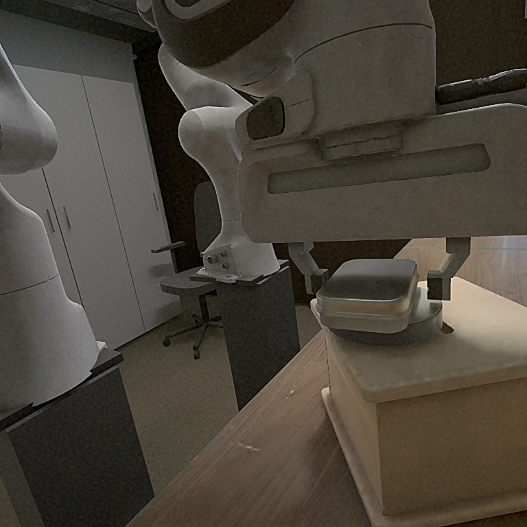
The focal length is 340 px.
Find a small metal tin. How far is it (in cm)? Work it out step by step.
Location: (347, 322)
Edge pixels: (321, 322), (408, 323)
Size in pixels = sqrt((408 - 321)^2 + (323 - 322)^2) = 87 px
Actual size: about 5.6 cm
Distance = focal length * actual size / size in pixels = 340 * 5.6 / 87 = 21.9 cm
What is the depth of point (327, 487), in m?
0.256
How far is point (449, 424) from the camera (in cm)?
20.6
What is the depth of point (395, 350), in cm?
22.2
